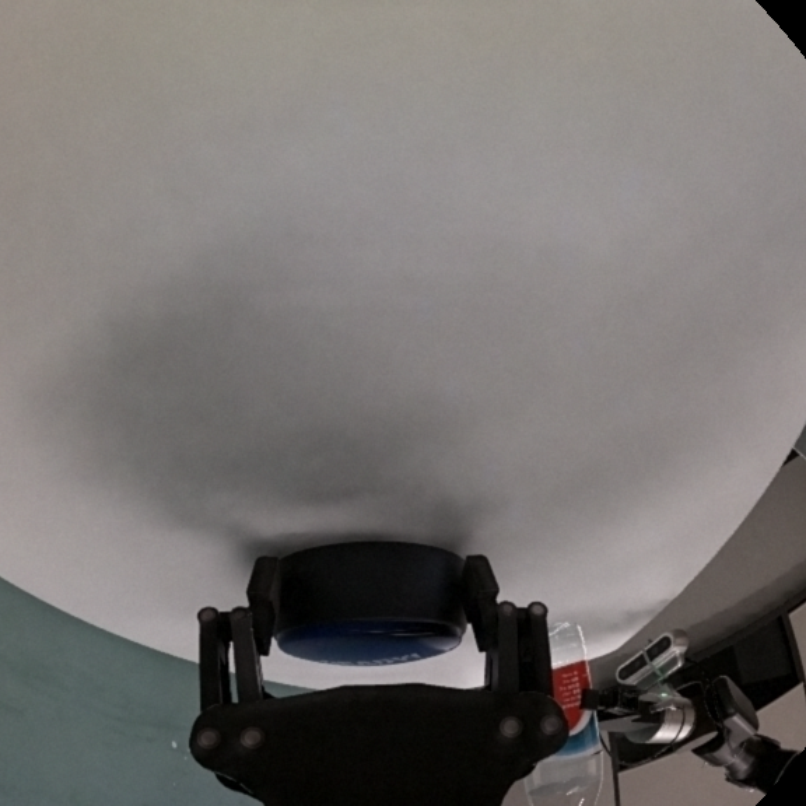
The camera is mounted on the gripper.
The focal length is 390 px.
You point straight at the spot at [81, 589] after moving 0.201 metres to the left and 0.099 metres down.
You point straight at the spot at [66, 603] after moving 0.271 metres to the left and 0.165 metres down.
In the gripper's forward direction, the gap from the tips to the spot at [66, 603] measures 0.081 metres.
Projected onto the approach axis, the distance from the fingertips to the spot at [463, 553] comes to 0.015 metres.
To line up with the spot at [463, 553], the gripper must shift right.
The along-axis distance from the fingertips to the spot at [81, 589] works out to 0.054 metres.
